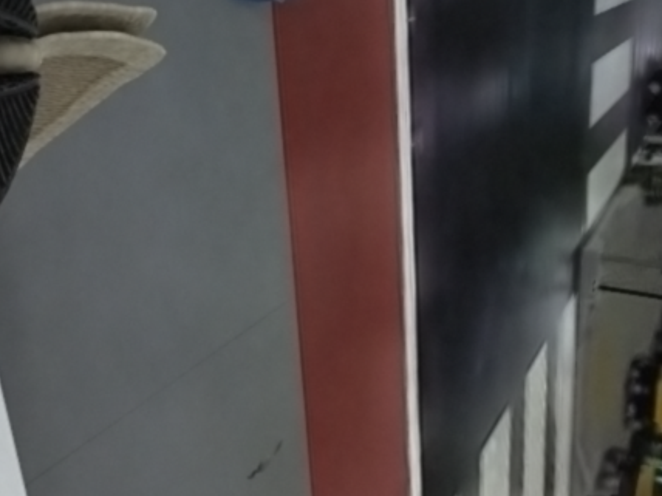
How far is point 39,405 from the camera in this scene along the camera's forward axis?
1.586 m

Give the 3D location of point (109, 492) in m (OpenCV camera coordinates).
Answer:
(-0.524, 0.571, 1.808)

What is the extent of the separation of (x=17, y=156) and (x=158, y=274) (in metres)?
1.709

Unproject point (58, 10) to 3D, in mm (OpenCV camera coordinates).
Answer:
(-85, -74, 225)

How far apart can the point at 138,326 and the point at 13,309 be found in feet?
1.209

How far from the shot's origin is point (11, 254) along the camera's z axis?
146.6 centimetres

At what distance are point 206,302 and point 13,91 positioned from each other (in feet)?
6.184

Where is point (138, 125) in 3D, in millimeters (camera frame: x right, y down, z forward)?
(-448, -285, 1710)

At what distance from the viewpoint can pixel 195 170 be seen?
75.22 inches

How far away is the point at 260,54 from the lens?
2.083 meters

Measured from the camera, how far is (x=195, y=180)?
1.916 m

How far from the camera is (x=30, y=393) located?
1.560 metres

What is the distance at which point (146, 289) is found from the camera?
1816 millimetres

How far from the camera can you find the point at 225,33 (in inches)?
76.09

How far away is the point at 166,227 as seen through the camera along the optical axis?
1.845 metres

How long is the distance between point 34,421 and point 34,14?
5.109 ft

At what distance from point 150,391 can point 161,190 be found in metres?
0.502
